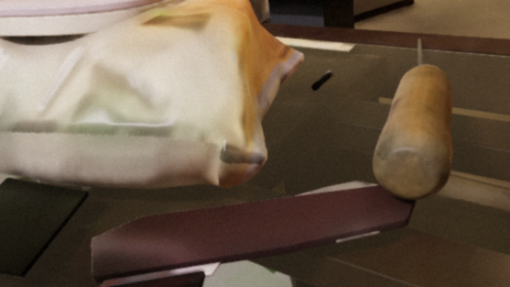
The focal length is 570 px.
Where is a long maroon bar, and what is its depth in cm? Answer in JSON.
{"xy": [226, 227], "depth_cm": 17.5}
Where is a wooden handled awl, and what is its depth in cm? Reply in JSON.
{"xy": [419, 153], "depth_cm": 16.3}
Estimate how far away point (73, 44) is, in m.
0.20
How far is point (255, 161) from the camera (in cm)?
18.3
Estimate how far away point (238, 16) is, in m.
0.20
